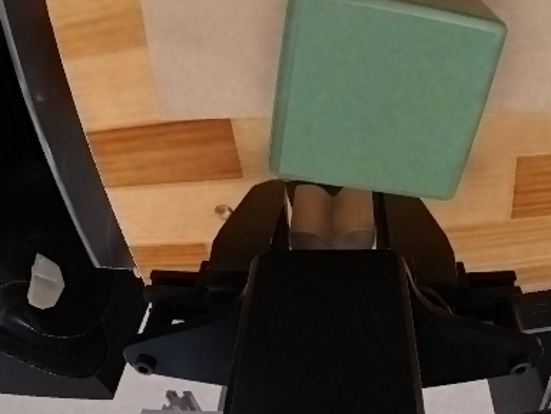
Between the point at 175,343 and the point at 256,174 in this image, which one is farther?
the point at 256,174

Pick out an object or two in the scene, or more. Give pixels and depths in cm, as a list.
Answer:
- green block (404, 129): 6.7 cm

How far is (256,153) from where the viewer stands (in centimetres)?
19.3

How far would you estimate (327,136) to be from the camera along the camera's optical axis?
0.069 metres

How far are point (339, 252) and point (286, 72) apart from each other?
41 millimetres

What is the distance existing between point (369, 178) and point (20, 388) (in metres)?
0.499

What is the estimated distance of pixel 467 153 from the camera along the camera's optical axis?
0.225 feet

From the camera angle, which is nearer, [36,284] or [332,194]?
[332,194]

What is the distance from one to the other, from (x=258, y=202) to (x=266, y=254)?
54mm

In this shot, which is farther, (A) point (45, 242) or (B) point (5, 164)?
(A) point (45, 242)

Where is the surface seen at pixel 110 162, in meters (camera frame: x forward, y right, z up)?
(0.205, -0.069, 0.017)

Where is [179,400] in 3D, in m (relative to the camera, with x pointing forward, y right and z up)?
(0.352, -0.073, -0.142)

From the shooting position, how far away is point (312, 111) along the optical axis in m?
0.067

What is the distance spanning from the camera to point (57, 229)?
14.16 inches

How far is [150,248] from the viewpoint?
23.0cm

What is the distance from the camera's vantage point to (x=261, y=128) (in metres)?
0.187

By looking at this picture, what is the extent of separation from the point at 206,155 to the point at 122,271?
320 mm

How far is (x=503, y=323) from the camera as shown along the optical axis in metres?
0.115
